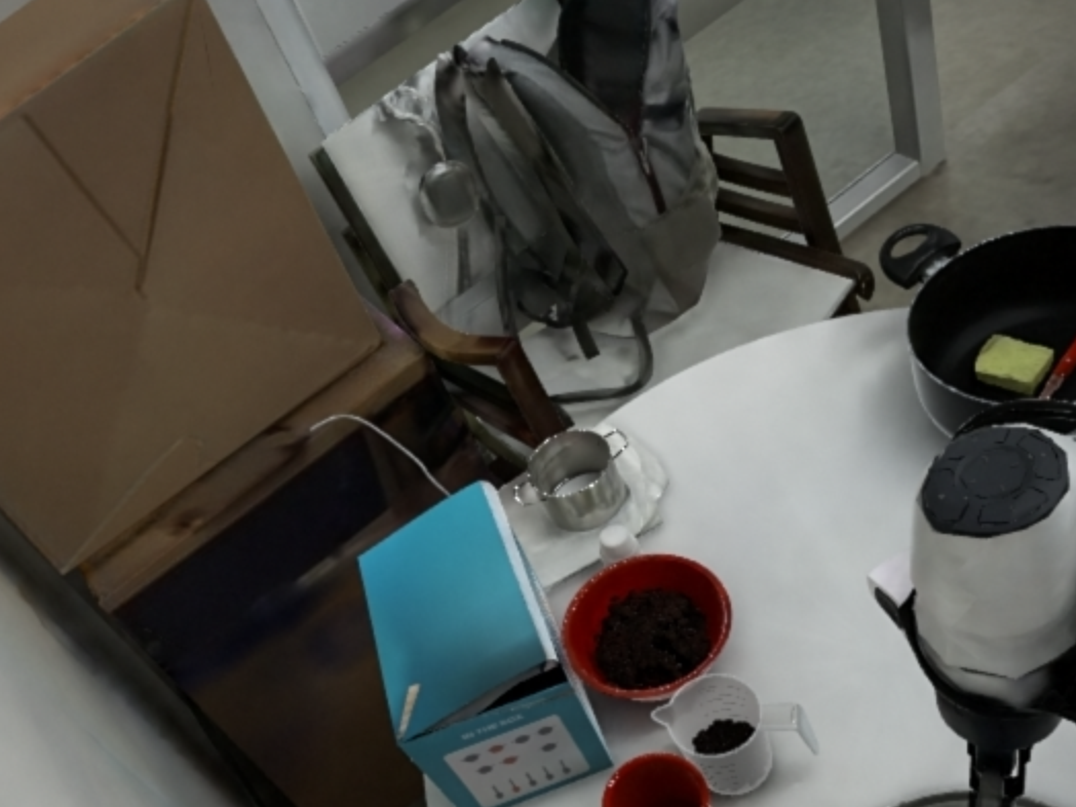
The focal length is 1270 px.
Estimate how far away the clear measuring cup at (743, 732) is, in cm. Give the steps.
True size ≈ 10.0 cm
Endpoints: (698, 677), (771, 766)
Size in pixels = √((771 − 698)² + (766 − 677)²) = 115 px
Distance = focal length × true size / size in pixels = 1270 × 10.0 / 115 = 110.4 cm
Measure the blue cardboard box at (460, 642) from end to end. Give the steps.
True size ≈ 28.4 cm
Endpoints: (412, 521), (524, 800)
Size in pixels = √((524 − 412)² + (800 − 521)²) = 301 px
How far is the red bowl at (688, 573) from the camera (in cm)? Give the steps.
True size ≈ 16.2 cm
Endpoints: (563, 627), (731, 627)
Size in pixels = 731 − 563 = 168 px
Distance = focal length × true size / size in pixels = 1270 × 16.2 / 168 = 122.5 cm
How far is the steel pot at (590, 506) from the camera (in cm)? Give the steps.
True size ≈ 11.0 cm
Endpoints: (570, 431), (570, 531)
Size in pixels = 531 − 431 = 100 px
Distance = focal length × true size / size in pixels = 1270 × 11.0 / 100 = 139.7 cm
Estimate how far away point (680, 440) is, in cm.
141.5
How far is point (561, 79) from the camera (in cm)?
157.6
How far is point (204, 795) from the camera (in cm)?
183.5
